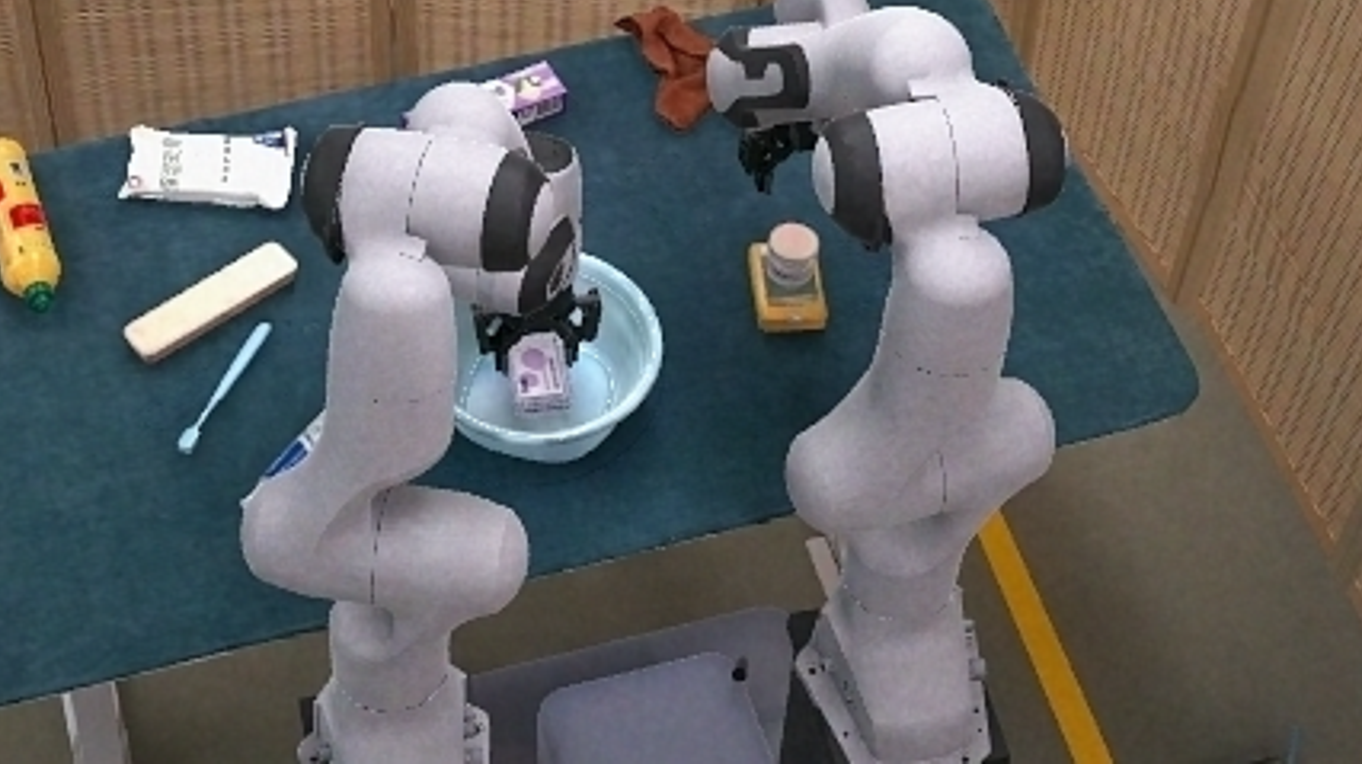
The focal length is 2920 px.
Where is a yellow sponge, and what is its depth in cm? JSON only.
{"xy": [765, 311], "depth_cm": 322.4}
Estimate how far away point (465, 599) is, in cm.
255.9
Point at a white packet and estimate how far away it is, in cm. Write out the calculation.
Location: (250, 180)
Edges: (131, 156), (290, 170)
Size in the image = √((290 - 131)² + (170 - 156)²) = 160 px
Actual size ≈ 18.4 cm
Depth = focal length × actual size / size in the image = 2920 × 18.4 / 160 = 335.8 cm
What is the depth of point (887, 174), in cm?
244.7
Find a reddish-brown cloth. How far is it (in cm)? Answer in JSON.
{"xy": [688, 100], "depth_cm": 344.7}
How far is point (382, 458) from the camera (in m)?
2.489
